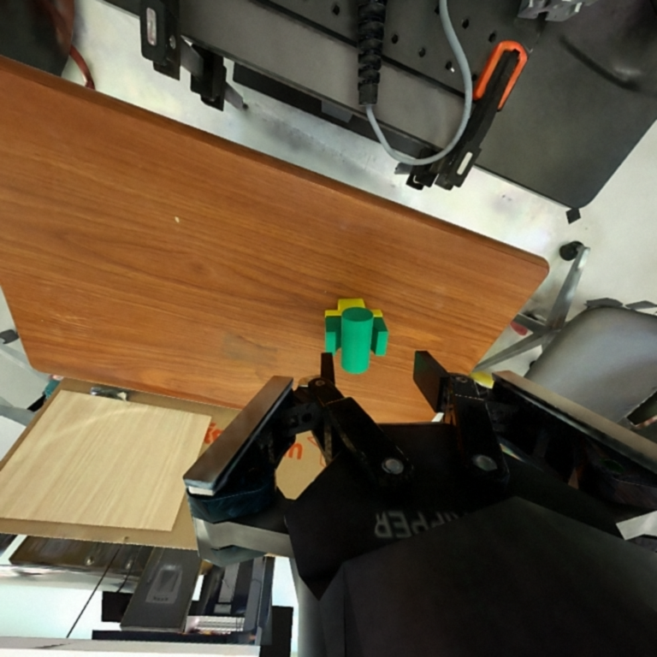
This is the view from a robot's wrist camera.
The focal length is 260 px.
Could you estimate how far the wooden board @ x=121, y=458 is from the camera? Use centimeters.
36.2 cm.
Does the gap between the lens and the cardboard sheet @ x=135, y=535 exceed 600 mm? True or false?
False.
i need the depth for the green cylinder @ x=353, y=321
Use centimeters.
22.6 cm.
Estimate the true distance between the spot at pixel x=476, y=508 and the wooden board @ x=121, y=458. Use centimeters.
46.5 cm.
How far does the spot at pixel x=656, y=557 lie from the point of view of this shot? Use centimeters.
4.2 cm.
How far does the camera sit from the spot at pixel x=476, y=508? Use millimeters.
65 mm.
